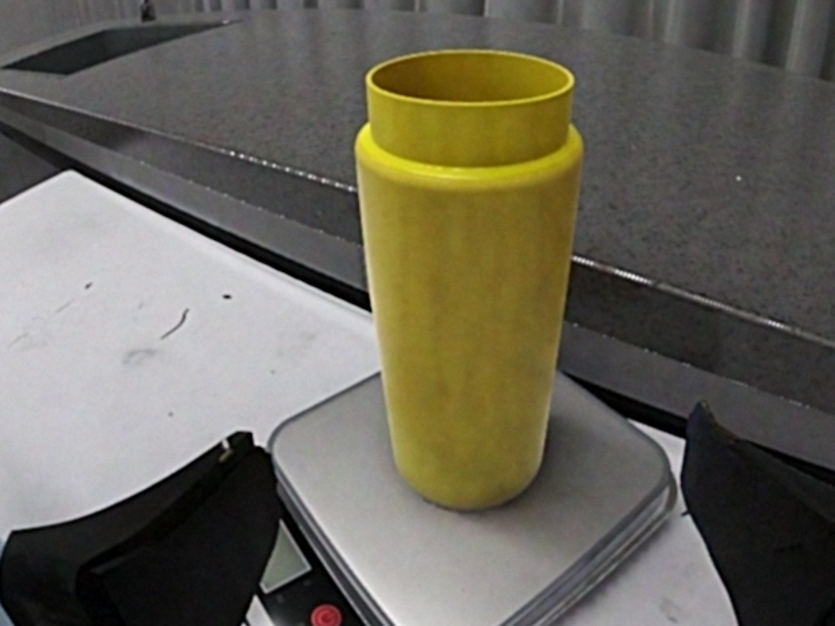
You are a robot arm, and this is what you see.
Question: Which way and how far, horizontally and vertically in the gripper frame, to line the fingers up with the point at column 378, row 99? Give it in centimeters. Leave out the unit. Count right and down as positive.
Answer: -2.3, -8.3

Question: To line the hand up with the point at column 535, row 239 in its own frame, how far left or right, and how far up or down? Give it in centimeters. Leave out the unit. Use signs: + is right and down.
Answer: 1.6, -4.8

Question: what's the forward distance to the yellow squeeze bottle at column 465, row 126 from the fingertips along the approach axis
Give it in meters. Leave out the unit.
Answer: 0.016

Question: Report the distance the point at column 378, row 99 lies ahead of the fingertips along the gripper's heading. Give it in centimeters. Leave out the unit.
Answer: 2.6

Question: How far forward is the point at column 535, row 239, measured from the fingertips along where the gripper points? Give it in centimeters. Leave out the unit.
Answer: 2.6

